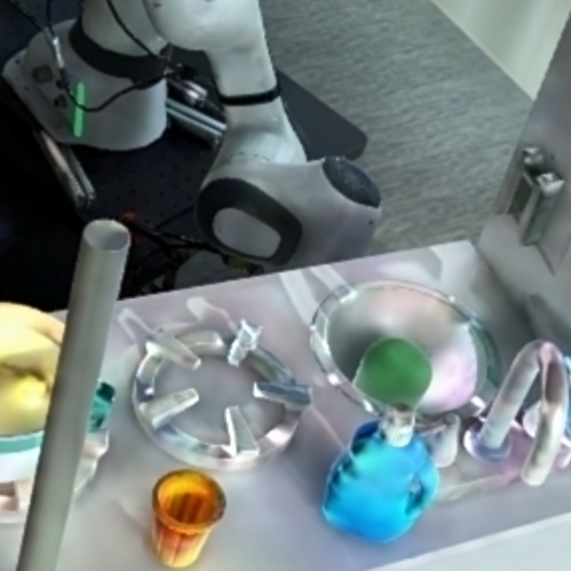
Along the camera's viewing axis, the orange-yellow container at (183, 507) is 1.14 m out.
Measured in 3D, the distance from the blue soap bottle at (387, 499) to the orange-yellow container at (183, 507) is 0.15 m.
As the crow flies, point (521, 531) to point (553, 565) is 0.09 m.
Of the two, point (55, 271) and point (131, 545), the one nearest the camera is point (131, 545).
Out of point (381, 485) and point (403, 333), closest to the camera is point (381, 485).
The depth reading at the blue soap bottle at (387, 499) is 1.15 m.
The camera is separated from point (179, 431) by 1.21 m.
